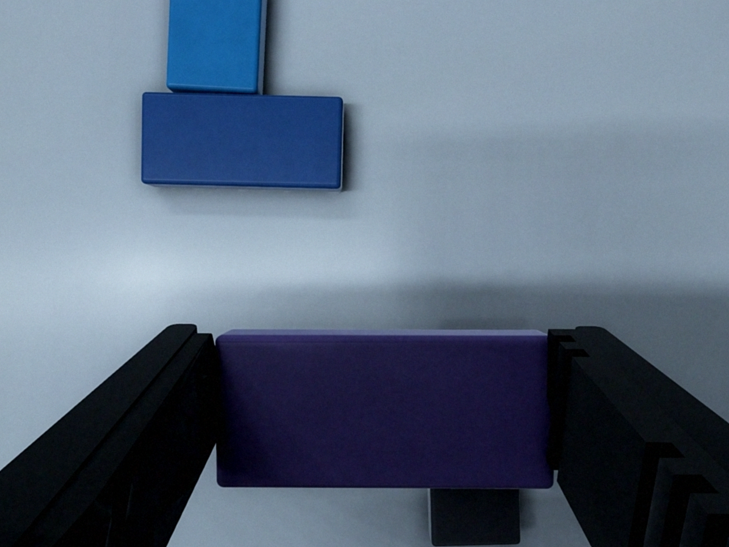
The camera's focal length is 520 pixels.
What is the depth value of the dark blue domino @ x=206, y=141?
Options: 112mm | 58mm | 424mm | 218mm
112mm
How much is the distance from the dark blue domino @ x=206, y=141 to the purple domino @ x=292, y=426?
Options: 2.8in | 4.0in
2.8in
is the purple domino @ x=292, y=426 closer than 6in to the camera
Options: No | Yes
Yes
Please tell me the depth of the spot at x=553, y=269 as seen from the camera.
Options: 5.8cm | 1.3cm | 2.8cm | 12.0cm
12.0cm
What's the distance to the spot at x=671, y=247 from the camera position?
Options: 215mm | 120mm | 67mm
120mm
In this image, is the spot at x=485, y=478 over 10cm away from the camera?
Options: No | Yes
No
